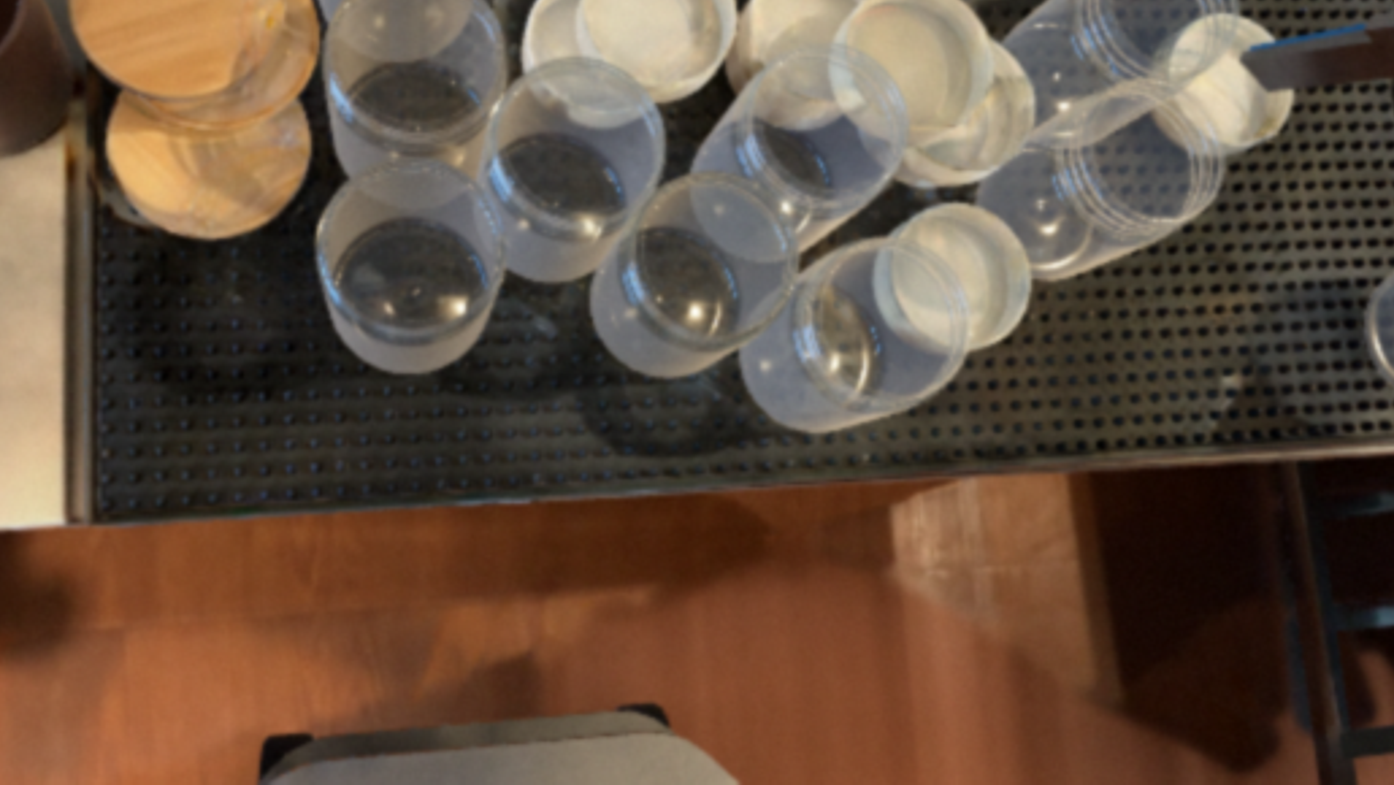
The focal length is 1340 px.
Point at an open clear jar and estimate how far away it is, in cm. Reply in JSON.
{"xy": [1084, 188], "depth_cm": 49.3}
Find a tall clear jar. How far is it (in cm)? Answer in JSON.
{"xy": [878, 309], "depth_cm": 54.4}
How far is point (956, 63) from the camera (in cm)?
53.8
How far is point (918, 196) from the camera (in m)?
0.579
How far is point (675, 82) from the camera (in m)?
0.516
